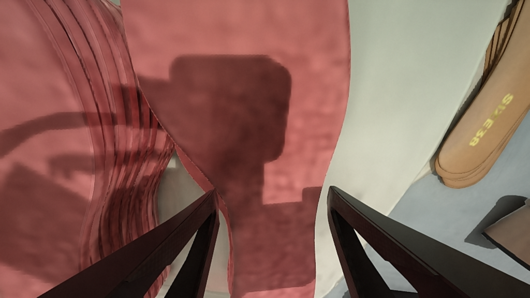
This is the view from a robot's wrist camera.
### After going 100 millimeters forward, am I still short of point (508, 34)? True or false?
False

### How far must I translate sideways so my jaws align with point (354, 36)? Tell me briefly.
It's 60 millimeters right.

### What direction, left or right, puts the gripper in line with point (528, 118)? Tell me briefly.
Right, that's it.

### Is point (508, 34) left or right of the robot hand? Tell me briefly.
That's right.

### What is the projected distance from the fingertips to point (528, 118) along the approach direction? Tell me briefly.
About 59 millimeters along the axis.

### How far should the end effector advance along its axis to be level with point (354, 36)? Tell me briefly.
Roughly 61 millimeters.

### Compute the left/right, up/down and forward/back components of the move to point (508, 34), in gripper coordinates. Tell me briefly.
Shift 167 millimeters right, 92 millimeters up and 61 millimeters forward.

